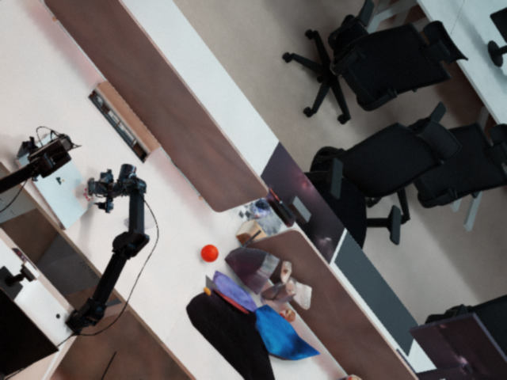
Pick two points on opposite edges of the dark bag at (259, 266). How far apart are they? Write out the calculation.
Actual size ≈ 19.5 cm
Edges: (242, 245), (269, 278)
Size in the image = √((269 - 242)² + (278 - 245)²) = 43 px
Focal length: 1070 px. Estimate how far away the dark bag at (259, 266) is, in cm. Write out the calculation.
Depth = focal length × actual size / size in the image = 1070 × 19.5 / 43 = 485.2 cm
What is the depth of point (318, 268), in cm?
472.6
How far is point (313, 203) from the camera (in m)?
5.35
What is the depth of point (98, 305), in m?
3.90
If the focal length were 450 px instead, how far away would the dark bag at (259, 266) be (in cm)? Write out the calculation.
Depth = focal length × actual size / size in the image = 450 × 19.5 / 43 = 204.1 cm
